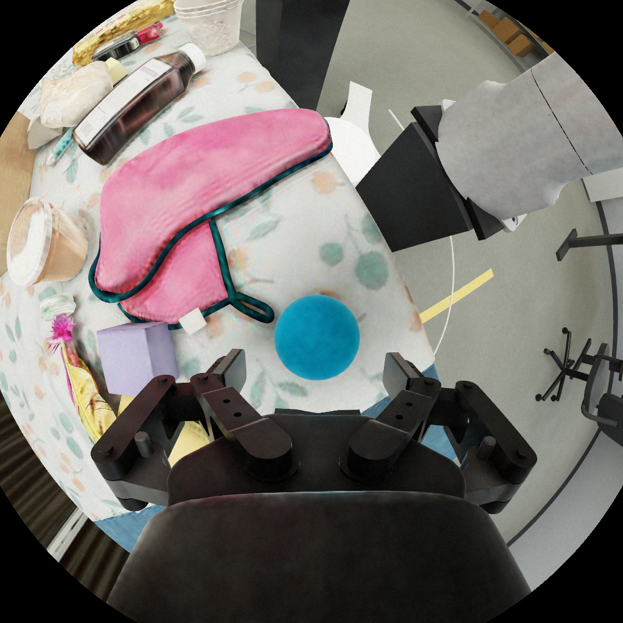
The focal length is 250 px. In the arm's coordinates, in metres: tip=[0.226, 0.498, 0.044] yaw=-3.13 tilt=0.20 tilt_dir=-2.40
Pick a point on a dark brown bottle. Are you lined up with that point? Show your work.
Dark brown bottle: at (107, 131)
Going straight down, the gripper lands at: (305, 344)
Error right in the image ~ -0.191 m
Error up in the image ~ 0.193 m
Image right, in the arm's axes = (cos(yaw), sin(yaw)) = (cos(-3.13), sin(-3.13)) = (-1.000, -0.012)
Image up, in the arm's axes = (-sin(yaw), cos(yaw)) = (0.012, -1.000)
Move = error right * image right + error up * image up = -0.191 * (-1.000, -0.012) + 0.193 * (0.012, -1.000) = (0.193, -0.191) m
Target = tip + move = (0.226, 0.498) + (0.193, -0.191) = (0.419, 0.307) m
Distance to move = sqrt(0.193**2 + (-0.191)**2) = 0.272 m
Lined up (within 0.02 m)? 0.272 >= 0.02, so no
